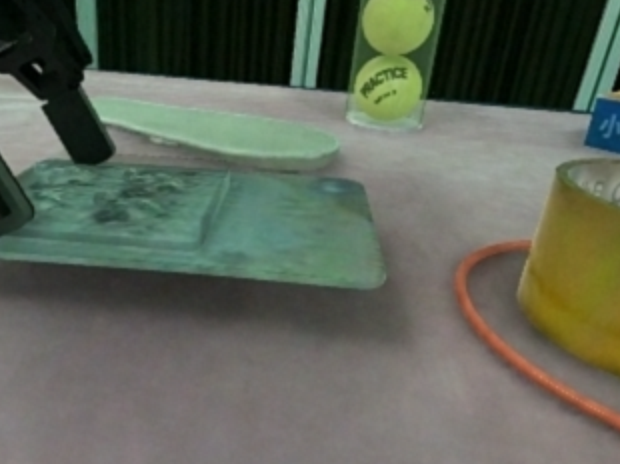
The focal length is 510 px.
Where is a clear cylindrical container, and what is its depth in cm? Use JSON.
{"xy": [413, 13], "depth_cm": 45.0}
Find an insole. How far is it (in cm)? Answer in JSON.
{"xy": [211, 141], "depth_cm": 39.5}
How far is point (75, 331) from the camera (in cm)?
19.2
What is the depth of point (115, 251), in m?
0.19
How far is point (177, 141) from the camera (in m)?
0.40
